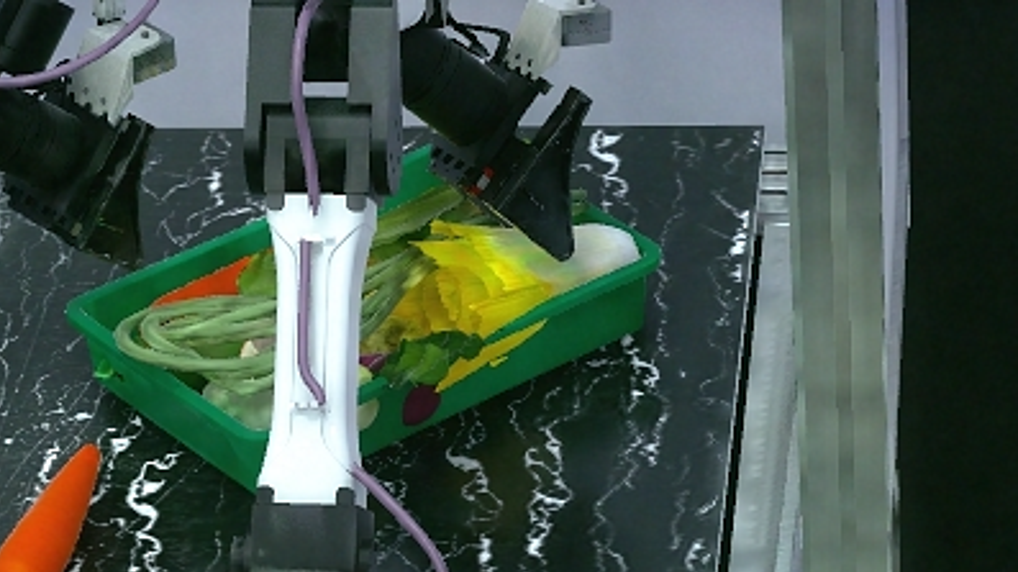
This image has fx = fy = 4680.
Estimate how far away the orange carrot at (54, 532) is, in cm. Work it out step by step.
Physical span ≈ 3.8 cm
Edge pixels: (25, 515), (74, 544)
Span in pixels = √((74 − 25)² + (544 − 515)²) = 57 px
Depth = focal length × physical span / span in pixels = 4680 × 3.8 / 57 = 312.0 cm
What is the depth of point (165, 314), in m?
3.29
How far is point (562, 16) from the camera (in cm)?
321.7
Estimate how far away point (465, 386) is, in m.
3.26
